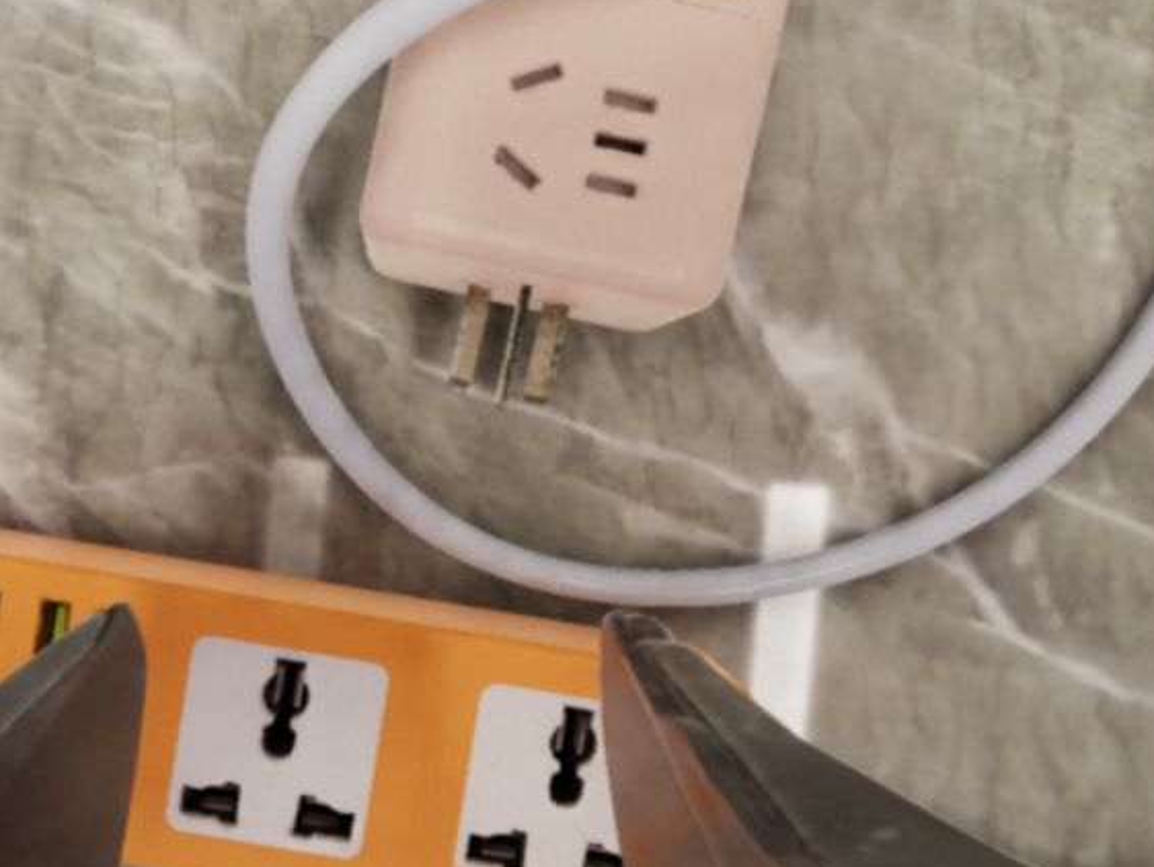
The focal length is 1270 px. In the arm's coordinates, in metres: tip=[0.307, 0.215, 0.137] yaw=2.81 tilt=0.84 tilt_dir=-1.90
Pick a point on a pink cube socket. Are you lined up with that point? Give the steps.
Pink cube socket: at (580, 144)
Where the gripper would land, going straight down: (383, 517)
Gap right in the picture ≈ 0.032 m
Gap up in the picture ≈ 0.059 m
Picture right, in the arm's axes = (cos(yaw), sin(yaw)) = (cos(2.81), sin(2.81)) = (-0.946, 0.326)
Picture up, in the arm's axes = (-sin(yaw), cos(yaw)) = (-0.326, -0.946)
Move = gap right · picture right + gap up · picture up = 0.032 · (-0.946, 0.326) + 0.059 · (-0.326, -0.946) = (-0.050, -0.045) m
Goal = tip + move = (0.307, 0.215) + (-0.050, -0.045) = (0.257, 0.170) m
Distance to move = √((-0.050)² + (-0.045)²) = 0.067 m
Lined up (within 0.02 m)? 0.067 ≥ 0.02, so no
